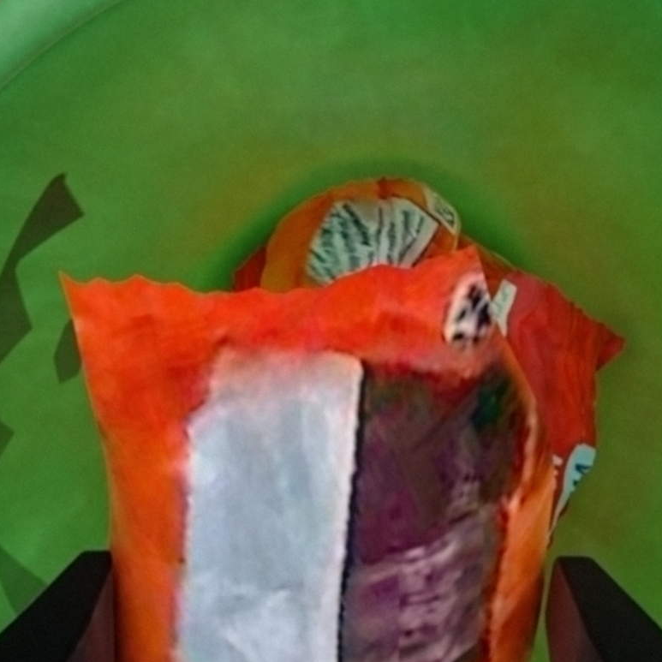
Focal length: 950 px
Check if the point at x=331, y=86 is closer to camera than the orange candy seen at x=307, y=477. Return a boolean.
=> false
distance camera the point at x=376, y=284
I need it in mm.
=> ~103 mm
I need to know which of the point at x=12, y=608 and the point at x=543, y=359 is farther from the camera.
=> the point at x=543, y=359
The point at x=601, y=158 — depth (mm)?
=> ~172 mm
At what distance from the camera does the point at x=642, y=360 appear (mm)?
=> ~209 mm
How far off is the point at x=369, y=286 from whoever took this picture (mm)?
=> ~103 mm
